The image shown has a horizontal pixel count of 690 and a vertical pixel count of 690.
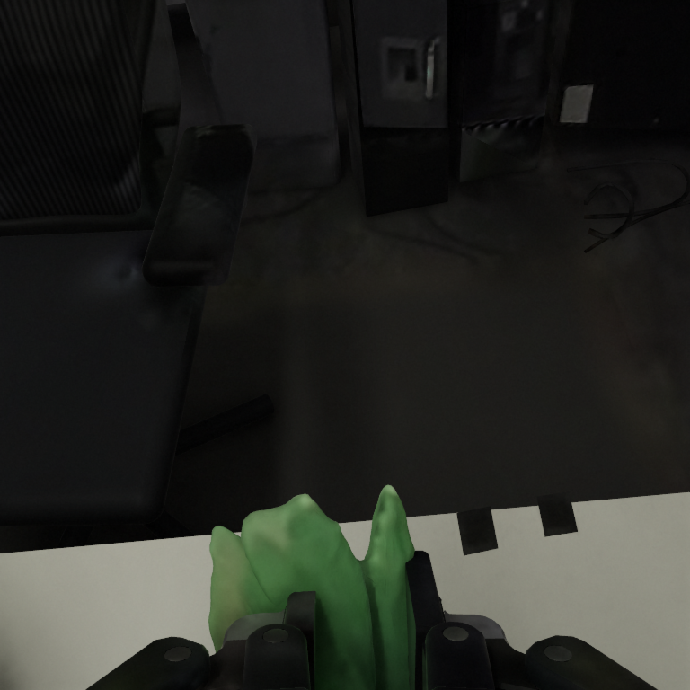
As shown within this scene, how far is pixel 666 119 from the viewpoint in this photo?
1799 mm

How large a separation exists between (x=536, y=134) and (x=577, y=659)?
1698 mm

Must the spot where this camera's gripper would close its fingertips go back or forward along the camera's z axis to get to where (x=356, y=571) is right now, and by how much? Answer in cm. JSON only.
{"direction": "back", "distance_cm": 2.1}

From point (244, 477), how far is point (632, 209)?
103.6 centimetres

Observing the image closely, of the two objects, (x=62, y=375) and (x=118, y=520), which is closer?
(x=118, y=520)

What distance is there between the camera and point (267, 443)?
1.339 metres

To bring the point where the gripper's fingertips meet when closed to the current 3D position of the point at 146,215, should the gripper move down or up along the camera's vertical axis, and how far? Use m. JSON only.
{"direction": "up", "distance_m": 0.251}

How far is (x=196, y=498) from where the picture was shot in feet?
4.199

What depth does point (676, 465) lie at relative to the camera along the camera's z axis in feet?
4.074

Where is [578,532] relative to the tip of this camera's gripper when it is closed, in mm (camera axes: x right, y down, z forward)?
(116, 34, 189)

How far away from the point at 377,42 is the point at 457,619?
1.367 m

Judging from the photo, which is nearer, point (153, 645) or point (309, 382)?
point (153, 645)

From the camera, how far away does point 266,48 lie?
1.508m

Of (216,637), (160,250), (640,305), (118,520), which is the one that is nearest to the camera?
(216,637)

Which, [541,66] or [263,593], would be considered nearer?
[263,593]

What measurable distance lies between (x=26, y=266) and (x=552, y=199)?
1.165 meters

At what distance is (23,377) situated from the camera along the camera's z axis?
902mm

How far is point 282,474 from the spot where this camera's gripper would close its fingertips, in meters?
1.124

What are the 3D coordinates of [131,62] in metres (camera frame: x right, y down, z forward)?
(-0.255, -0.338, 0.876)

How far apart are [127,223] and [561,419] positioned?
81.5 centimetres

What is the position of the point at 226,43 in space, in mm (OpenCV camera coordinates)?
(-242, -616, 1496)

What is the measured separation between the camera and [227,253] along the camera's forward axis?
73.7 cm

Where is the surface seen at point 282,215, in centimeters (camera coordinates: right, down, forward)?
(-14.9, -30.9, 174.3)

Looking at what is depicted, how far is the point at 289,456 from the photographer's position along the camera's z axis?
131.7cm

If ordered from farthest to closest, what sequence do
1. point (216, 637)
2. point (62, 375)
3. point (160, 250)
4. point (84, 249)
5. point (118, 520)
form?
point (84, 249)
point (62, 375)
point (118, 520)
point (160, 250)
point (216, 637)

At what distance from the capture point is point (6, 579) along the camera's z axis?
1.273 ft

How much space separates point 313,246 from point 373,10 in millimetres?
526
